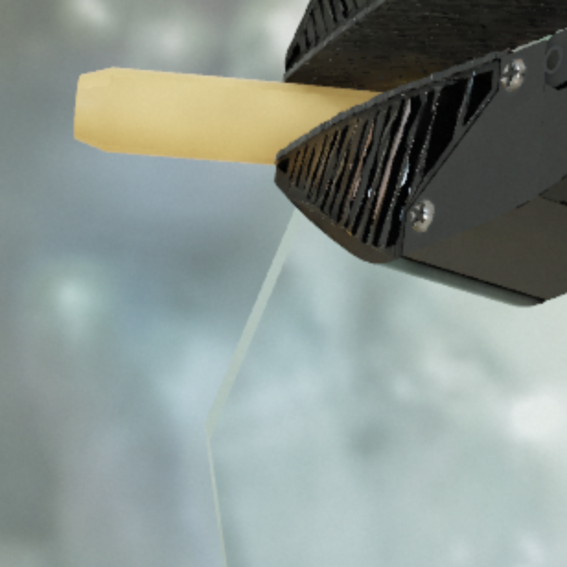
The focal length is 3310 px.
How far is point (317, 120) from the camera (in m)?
0.508
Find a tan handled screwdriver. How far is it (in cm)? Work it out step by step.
Location: (267, 127)
Edge pixels: (223, 161), (230, 77)
Size in pixels = √((230 - 223)² + (161 - 77)²) = 84 px
Actual size ≈ 1.3 cm
Distance = focal length × actual size / size in pixels = 3310 × 1.3 / 84 = 51.2 cm
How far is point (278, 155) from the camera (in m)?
0.508
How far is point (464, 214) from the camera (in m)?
0.453
